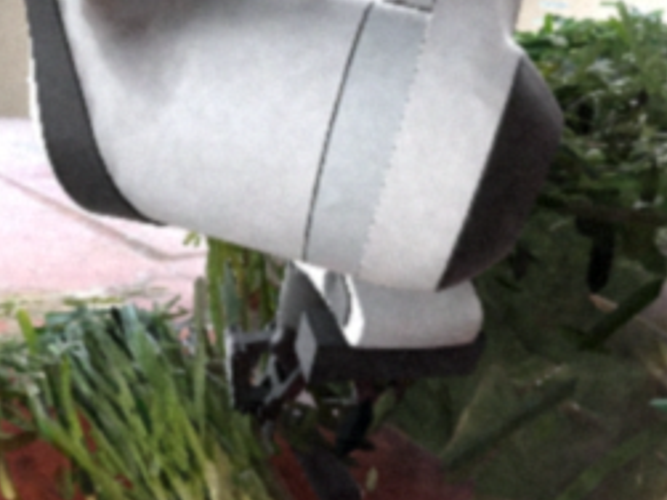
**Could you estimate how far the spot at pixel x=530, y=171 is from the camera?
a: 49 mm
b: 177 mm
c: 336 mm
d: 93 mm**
b

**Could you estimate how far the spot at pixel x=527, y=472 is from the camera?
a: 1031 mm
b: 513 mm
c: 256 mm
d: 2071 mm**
b

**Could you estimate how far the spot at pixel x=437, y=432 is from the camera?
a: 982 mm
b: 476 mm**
b

